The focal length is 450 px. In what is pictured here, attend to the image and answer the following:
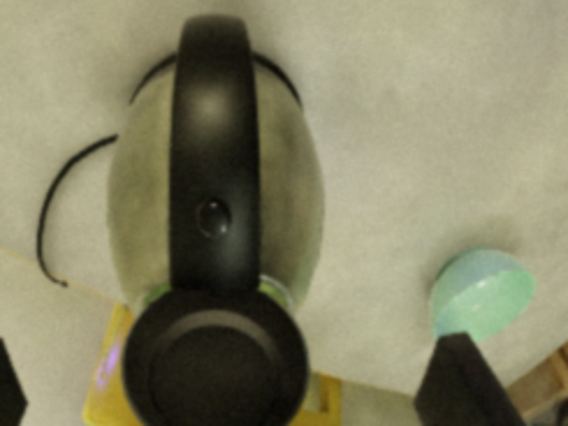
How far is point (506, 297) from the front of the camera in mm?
577

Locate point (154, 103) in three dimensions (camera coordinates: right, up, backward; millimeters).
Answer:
(-85, 72, -280)

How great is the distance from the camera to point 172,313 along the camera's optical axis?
0.641ft

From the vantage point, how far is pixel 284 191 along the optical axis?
0.798 ft

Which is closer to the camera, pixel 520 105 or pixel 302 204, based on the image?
pixel 302 204

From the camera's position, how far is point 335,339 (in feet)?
2.096

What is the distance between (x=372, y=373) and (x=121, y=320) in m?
0.418

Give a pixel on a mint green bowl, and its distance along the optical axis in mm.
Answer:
[488,304], 595 mm

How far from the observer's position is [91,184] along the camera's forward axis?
0.421 meters

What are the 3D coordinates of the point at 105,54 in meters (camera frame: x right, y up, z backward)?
(-0.150, 0.132, -0.340)

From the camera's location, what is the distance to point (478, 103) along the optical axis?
421 millimetres

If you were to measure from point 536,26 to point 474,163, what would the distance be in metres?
0.162

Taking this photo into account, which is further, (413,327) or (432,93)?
(413,327)

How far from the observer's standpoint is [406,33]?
1.199ft

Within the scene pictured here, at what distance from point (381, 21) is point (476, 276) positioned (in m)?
0.307

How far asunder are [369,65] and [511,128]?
191 mm

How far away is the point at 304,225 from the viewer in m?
0.248

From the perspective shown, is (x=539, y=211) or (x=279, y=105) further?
(x=539, y=211)
